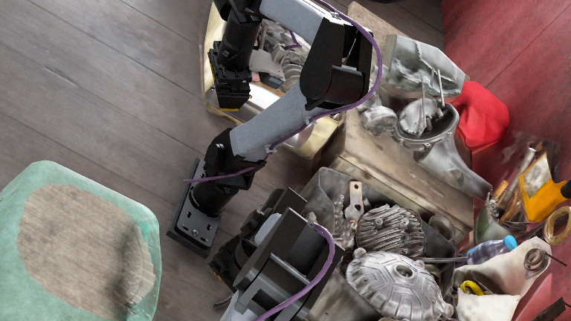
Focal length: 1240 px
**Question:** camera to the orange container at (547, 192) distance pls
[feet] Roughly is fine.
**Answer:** 8

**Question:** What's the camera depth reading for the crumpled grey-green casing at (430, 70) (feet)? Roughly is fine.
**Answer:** 8

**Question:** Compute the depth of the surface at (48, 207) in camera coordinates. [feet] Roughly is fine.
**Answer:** 6

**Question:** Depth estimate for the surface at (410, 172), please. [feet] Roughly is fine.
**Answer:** 8

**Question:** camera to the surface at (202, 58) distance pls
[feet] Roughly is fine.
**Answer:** 8

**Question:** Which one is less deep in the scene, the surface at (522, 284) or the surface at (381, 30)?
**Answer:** surface at (522, 284)

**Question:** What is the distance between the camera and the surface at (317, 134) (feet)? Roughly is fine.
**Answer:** 8

